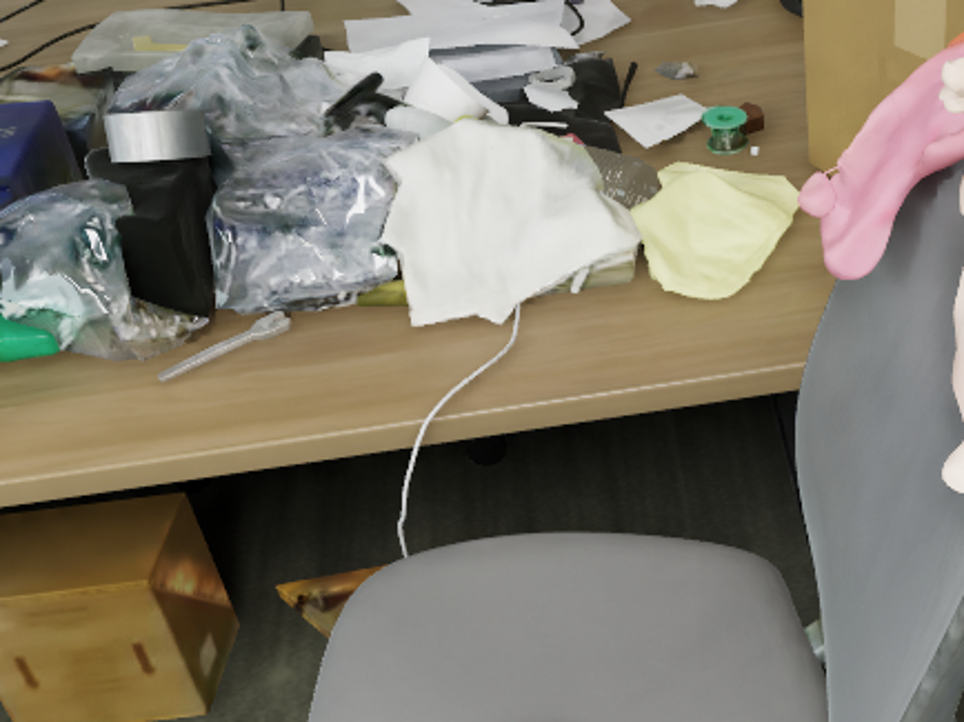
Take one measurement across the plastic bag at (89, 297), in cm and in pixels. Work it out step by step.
Physical size ~ 17.9 cm
Opposite edges: (26, 197), (128, 359)
Size in pixels = sqrt((128 - 26)**2 + (359 - 197)**2) = 191 px
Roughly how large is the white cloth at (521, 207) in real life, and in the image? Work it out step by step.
Physical size ~ 21.1 cm
Opposite edges: (393, 250), (601, 181)
Size in pixels = sqrt((601 - 393)**2 + (250 - 181)**2) = 219 px
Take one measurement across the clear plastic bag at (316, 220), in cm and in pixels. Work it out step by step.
Physical size ~ 17.3 cm
Opposite edges: (208, 232), (390, 212)
Size in pixels = sqrt((390 - 208)**2 + (232 - 212)**2) = 183 px
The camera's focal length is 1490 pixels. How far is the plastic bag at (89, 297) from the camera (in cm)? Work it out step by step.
Depth = focal length * physical size / size in pixels = 1490 * 17.9 / 191 = 139.6 cm
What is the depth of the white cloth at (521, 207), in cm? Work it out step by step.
Depth = focal length * physical size / size in pixels = 1490 * 21.1 / 219 = 143.6 cm
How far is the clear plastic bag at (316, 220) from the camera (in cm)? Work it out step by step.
Depth = focal length * physical size / size in pixels = 1490 * 17.3 / 183 = 140.9 cm
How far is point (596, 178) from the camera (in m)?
1.438
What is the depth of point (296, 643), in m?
2.121
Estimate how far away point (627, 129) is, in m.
1.626
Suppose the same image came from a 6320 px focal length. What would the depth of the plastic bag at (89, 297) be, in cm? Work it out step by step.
Depth = focal length * physical size / size in pixels = 6320 * 17.9 / 191 = 592.3 cm
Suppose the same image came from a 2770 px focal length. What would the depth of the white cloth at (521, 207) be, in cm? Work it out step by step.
Depth = focal length * physical size / size in pixels = 2770 * 21.1 / 219 = 266.9 cm
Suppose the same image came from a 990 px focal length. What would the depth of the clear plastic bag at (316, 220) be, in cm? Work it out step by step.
Depth = focal length * physical size / size in pixels = 990 * 17.3 / 183 = 93.6 cm
